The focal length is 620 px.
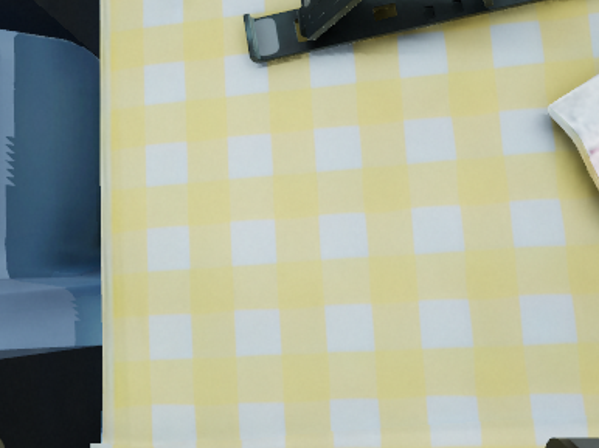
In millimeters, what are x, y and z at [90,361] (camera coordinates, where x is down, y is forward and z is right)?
(156, 687, -237)

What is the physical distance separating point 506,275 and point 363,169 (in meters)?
0.10

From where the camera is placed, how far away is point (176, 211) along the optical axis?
0.39 m

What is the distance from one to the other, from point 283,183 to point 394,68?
0.10 meters

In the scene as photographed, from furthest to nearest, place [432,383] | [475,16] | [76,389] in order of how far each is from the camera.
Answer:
1. [76,389]
2. [475,16]
3. [432,383]

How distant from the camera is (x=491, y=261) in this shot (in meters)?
0.36

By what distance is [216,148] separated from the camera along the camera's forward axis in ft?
1.27

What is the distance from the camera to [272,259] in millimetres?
373

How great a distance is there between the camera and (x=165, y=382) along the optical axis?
37.1 centimetres

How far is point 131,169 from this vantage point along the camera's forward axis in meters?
0.39

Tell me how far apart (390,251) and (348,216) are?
0.03m

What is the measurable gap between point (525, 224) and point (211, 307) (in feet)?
0.62

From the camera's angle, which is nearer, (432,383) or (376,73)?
(432,383)

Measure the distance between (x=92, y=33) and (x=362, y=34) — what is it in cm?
49.8

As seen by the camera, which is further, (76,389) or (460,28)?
(76,389)

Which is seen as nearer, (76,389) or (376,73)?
(376,73)

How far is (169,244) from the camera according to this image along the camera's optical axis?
382 millimetres

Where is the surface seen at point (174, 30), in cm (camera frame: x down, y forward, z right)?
(-12.8, 40.1, -8.3)

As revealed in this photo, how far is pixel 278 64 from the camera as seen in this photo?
38.9 centimetres

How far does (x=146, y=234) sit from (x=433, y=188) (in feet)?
0.59

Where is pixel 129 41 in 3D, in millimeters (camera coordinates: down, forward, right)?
(-123, 405, -114)

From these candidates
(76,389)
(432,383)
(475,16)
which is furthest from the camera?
(76,389)

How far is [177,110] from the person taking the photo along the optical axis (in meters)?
0.39
